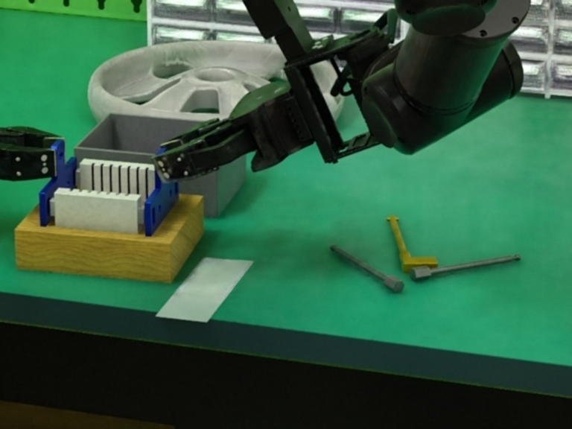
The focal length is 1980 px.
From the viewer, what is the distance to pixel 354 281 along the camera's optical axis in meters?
1.84

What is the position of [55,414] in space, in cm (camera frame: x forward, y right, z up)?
(276.7, -32.2, -27.9)

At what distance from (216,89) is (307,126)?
1.517ft

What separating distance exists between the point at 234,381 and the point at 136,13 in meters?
0.58

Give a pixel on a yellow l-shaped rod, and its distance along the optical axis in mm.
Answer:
(403,255), 1874 mm

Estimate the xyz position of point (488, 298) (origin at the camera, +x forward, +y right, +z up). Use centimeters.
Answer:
(180.8, 18.5, -7.6)

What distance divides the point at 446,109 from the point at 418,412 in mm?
1223

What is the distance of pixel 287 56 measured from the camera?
177.1 cm

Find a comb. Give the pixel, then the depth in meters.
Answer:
[126,211], 1.830 meters

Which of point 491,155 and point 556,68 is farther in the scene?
point 556,68

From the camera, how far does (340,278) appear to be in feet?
6.06

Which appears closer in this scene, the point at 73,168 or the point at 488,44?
the point at 488,44

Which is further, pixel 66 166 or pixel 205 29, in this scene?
pixel 205 29

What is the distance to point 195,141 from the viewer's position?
1809mm

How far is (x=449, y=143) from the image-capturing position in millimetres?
2195

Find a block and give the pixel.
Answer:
(94,258)

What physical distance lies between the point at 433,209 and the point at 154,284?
33.2 centimetres

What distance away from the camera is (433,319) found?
1765 millimetres

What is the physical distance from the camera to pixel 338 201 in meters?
2.03

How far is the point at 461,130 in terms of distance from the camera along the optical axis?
2.23 meters
